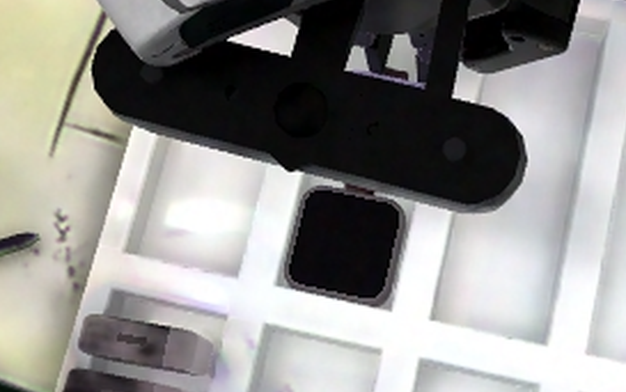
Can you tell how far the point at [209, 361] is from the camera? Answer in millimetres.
436 mm
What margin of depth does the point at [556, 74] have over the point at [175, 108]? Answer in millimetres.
185 mm
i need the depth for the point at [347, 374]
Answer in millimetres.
439 mm
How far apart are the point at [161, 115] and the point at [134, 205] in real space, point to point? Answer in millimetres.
178 mm
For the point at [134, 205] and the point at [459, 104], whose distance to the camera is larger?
the point at [134, 205]
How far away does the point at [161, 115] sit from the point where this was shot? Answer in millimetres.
278 mm
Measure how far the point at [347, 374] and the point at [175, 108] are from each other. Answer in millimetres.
197 mm
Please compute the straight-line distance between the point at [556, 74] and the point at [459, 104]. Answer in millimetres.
213 mm
